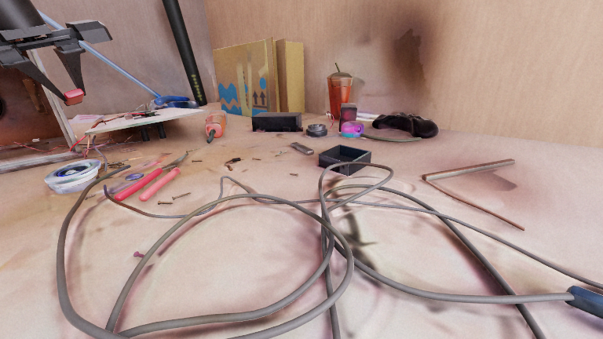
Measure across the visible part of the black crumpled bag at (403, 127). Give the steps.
True size ≈ 18.1 cm
Endpoints: (373, 127), (437, 127)
Apparent size = 437 − 373 = 64 px
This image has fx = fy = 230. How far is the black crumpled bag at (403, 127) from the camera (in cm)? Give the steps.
Depth = focal length × true size ÷ apparent size = 230 × 18.1 ÷ 64 = 65.0 cm
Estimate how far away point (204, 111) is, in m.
0.58
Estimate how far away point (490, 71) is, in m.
0.58
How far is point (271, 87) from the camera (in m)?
0.83
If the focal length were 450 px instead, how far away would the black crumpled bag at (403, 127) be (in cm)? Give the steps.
Depth = focal length × true size ÷ apparent size = 450 × 18.1 ÷ 64 = 127.3 cm
